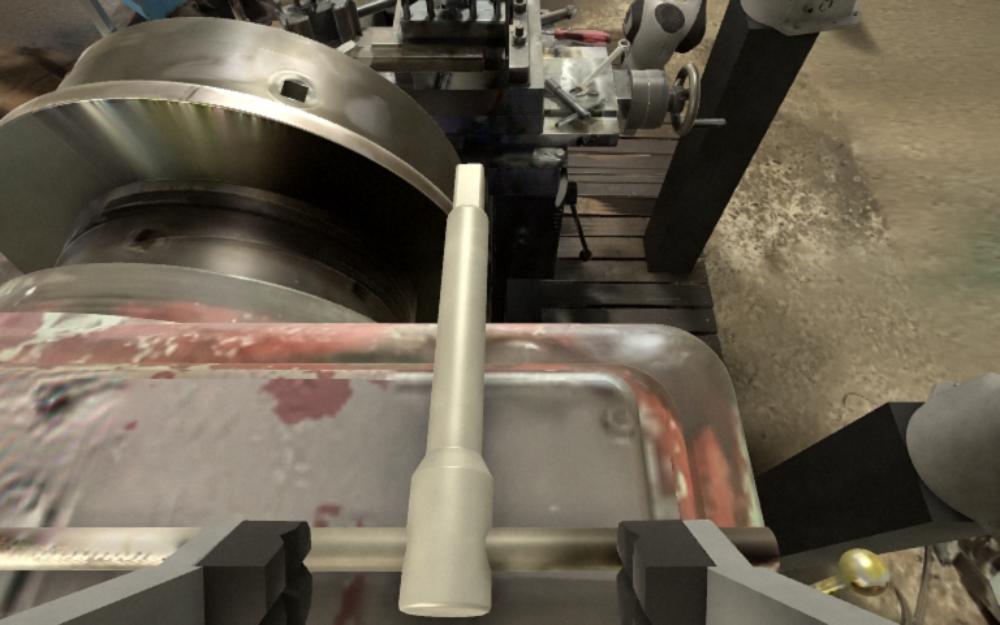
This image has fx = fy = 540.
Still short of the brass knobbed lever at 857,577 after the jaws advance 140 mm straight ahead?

yes

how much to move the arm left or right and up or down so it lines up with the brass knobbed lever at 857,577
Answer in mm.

right 219 mm, down 130 mm

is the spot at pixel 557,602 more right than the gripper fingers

yes

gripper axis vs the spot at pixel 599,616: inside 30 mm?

no

